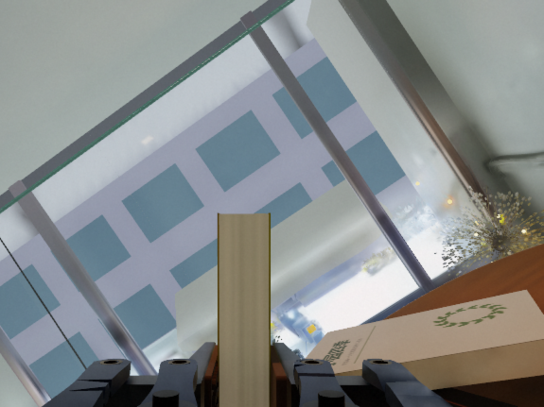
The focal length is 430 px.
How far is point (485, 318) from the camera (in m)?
0.387
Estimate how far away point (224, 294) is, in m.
0.142
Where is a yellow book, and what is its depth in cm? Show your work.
Pixel: (245, 354)
Opposite edges: (217, 311), (270, 311)
Apparent size = 270 - 217 = 53 px
Actual size ~ 1.7 cm
Distance = focal length * actual size / apparent size = 430 * 1.7 / 53 = 13.8 cm
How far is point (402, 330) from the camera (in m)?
0.433
